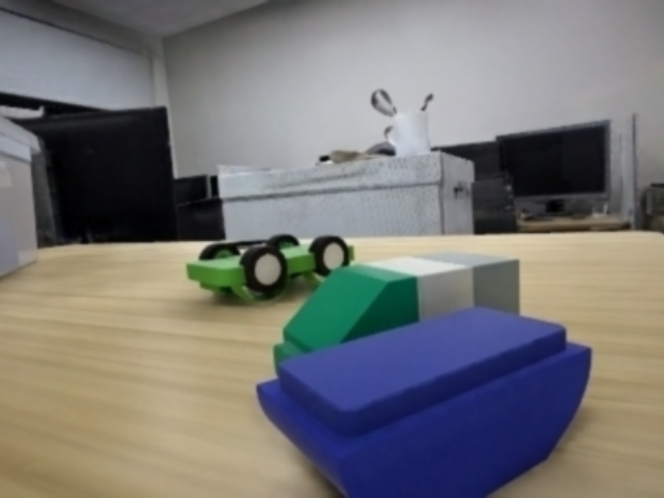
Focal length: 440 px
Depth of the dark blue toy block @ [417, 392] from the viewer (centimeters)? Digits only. 7
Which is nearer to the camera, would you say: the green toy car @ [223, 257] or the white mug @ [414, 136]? green toy car
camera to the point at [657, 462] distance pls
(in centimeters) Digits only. 8
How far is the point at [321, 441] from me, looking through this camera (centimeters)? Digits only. 7
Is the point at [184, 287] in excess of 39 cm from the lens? no
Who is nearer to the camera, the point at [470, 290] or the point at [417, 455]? point at [417, 455]
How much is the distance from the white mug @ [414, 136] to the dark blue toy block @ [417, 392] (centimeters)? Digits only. 80
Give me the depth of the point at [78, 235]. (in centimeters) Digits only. 109
